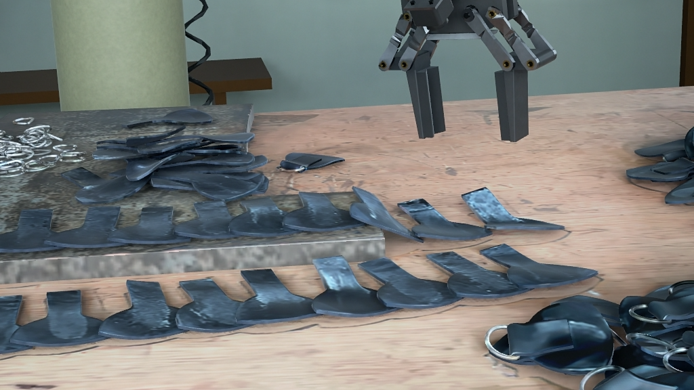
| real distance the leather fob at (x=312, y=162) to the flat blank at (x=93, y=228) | 24.9 centimeters |
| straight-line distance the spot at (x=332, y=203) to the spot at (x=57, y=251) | 18.2 centimeters |
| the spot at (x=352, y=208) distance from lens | 74.9 centimeters |
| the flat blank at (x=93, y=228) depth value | 75.3 centimeters |
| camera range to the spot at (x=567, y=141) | 101.8 centimeters |
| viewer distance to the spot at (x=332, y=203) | 78.9 centimeters |
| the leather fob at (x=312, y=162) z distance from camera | 95.8 centimeters |
